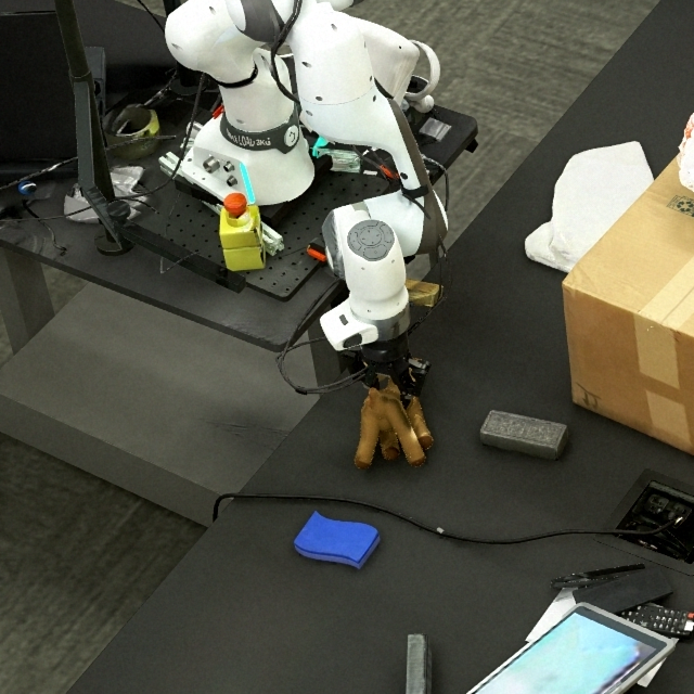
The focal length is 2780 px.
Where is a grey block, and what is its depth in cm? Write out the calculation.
Location: (518, 431)
Endpoints: (482, 426), (565, 443)
Span in pixels = sqrt((565 - 482)^2 + (443 - 426)^2) = 85 px
Actual span ≈ 13.0 cm
Depth = focal length * actual span / span in pixels = 2780 * 13.0 / 85 = 425.2 cm
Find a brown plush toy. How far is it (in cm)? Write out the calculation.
Location: (385, 423)
Endpoints: (361, 421), (428, 430)
Span in pixels = sqrt((428 - 361)^2 + (430 - 421)^2) = 68 px
Actual span ≈ 10.7 cm
Depth = focal length * actual span / span in pixels = 2780 * 10.7 / 68 = 437.4 cm
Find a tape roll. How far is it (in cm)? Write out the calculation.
Location: (141, 119)
Endpoints: (103, 128), (157, 118)
Span in pixels = sqrt((157 - 103)^2 + (128 - 118)^2) = 55 px
Actual span ≈ 9.2 cm
Depth = focal length * actual span / span in pixels = 2780 * 9.2 / 55 = 465.0 cm
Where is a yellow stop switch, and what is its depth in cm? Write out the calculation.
Location: (238, 239)
Endpoints: (237, 193), (245, 269)
Span in pixels = sqrt((245 - 237)^2 + (269 - 193)^2) = 76 px
Actual span ≈ 12.7 cm
Depth = focal length * actual span / span in pixels = 2780 * 12.7 / 76 = 464.6 cm
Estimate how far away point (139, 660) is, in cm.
404.8
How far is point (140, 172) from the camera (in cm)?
462.1
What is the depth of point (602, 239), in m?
4.17
